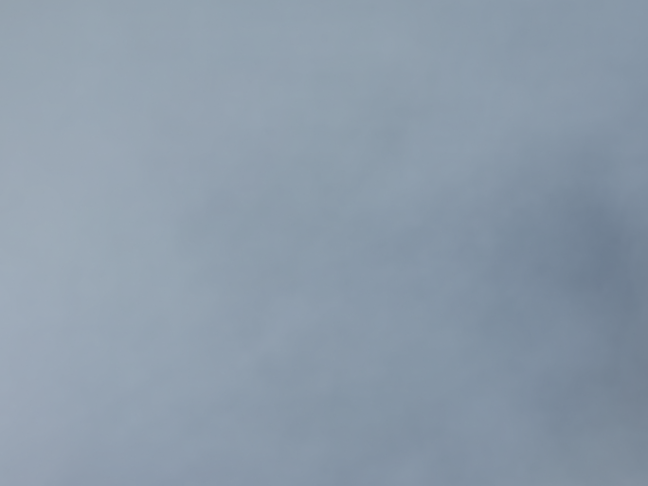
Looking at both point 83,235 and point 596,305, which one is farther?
point 596,305

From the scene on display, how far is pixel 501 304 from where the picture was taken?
356mm

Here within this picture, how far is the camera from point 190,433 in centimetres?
32.6

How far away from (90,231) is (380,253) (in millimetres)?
102

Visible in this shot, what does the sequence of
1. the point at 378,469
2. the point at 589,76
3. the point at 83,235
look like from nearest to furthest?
1. the point at 83,235
2. the point at 589,76
3. the point at 378,469

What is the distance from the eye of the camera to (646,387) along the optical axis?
400 mm

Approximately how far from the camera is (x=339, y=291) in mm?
328

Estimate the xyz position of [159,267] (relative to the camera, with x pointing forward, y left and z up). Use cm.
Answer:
(30.0, 5.4, -0.8)

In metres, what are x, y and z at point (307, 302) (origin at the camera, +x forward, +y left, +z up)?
(0.325, 0.006, -0.021)

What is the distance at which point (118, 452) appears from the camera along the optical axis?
0.318 meters

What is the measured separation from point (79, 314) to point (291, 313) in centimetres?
7.3

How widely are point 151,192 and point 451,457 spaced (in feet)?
0.554

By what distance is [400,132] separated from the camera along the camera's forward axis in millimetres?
314

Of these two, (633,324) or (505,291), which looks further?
(633,324)

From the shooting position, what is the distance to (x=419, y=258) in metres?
0.335

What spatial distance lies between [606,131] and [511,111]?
0.138 ft

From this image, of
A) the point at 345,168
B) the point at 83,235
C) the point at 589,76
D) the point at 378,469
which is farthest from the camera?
the point at 378,469

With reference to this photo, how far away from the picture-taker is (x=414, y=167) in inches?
12.64

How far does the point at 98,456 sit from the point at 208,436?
0.039m

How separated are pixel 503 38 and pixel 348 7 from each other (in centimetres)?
5.8

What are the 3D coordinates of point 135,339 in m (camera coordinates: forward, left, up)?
(0.305, 0.063, -0.032)

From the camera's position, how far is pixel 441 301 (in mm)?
346

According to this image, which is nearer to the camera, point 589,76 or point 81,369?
point 81,369
